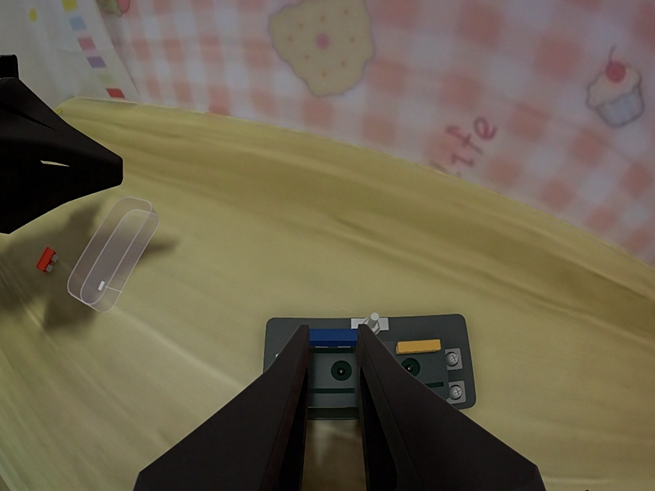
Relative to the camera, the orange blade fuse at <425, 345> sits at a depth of 11.7 cm.
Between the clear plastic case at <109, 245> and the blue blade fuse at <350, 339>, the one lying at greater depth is the clear plastic case.
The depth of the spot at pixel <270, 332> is 13.9 cm.
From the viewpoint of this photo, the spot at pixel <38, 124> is 7.8 cm away.
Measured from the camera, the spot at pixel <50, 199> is 10.1 cm away.
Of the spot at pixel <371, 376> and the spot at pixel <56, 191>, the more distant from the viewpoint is the spot at pixel <56, 191>.
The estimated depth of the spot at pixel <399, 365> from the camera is 7.0 cm.
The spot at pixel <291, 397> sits 6.0 cm from the camera.
